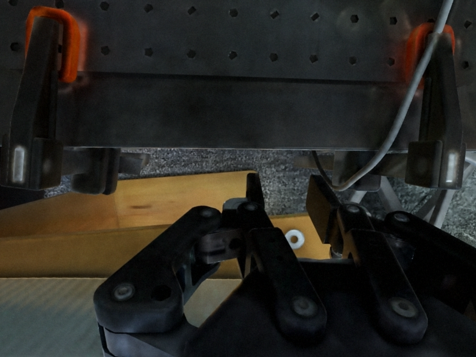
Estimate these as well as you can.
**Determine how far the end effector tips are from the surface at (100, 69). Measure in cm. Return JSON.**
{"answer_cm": 12.9}

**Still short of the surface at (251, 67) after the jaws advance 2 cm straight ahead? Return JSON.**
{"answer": true}

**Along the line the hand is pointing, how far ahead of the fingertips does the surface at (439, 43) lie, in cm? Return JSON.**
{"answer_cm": 3.7}

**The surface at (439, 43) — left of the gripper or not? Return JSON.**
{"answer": false}

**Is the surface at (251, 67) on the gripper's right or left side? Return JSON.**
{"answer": "left"}

